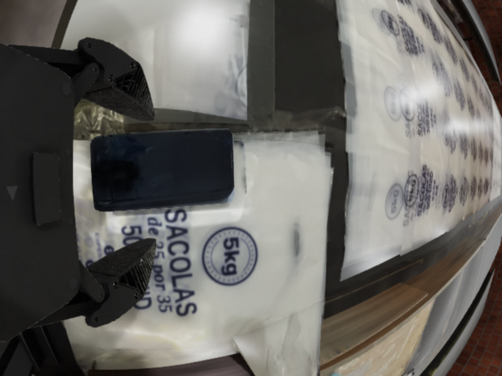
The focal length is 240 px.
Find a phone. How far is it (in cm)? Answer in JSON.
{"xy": [201, 173], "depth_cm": 24.0}
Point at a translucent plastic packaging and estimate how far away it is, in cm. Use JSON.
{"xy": [265, 354], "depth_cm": 24.3}
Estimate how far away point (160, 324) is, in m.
0.223
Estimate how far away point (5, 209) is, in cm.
3.8
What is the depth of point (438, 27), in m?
0.537
